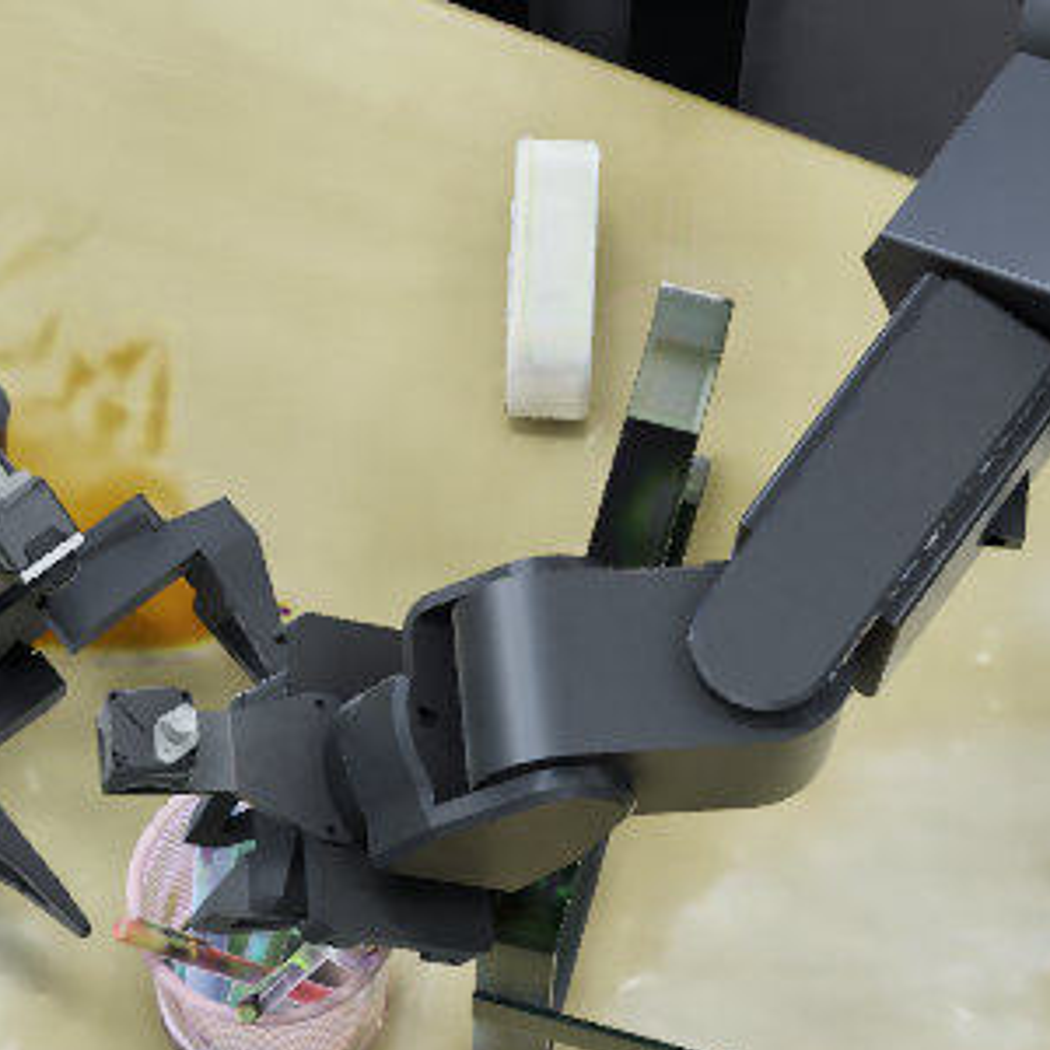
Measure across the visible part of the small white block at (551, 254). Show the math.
Real span ≈ 9.5 cm
Opposite edges: (545, 415), (556, 140)
Span in the image = √((556 − 545)² + (415 − 140)²) = 275 px
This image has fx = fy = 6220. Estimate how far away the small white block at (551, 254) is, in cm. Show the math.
Distance = focal length × real span / span in the image = 6220 × 9.5 / 275 = 214.9 cm
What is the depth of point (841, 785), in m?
2.139
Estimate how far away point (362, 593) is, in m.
2.149
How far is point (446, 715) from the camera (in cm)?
183.3
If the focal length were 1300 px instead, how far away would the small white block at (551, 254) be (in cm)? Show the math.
Distance = focal length × real span / span in the image = 1300 × 9.5 / 275 = 44.9 cm
